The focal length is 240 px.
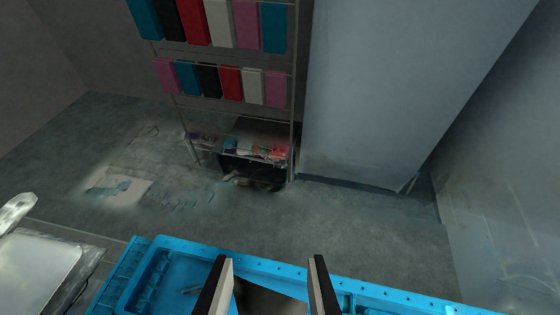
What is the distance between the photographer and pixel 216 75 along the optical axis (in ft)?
3.70

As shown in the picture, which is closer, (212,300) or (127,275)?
(212,300)

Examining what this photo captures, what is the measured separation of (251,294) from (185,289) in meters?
0.07

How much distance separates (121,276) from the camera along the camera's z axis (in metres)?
0.18

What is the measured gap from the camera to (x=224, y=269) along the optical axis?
113 mm

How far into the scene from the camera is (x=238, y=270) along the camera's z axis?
7.21 inches

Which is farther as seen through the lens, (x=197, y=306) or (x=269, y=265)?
(x=269, y=265)

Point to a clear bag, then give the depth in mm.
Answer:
[69,289], 170 mm

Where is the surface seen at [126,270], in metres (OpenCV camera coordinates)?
(-0.117, 0.086, 0.183)

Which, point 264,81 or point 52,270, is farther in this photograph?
point 264,81

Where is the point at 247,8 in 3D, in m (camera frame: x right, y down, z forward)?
(-0.117, -0.537, 0.866)

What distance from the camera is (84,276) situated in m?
0.18

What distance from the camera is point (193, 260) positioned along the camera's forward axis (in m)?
0.19

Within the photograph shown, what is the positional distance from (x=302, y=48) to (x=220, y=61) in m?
0.66

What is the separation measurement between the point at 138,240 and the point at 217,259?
0.12 metres

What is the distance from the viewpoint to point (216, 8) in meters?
0.88

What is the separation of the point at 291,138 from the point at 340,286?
1.23 metres

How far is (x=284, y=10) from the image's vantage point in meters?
0.83
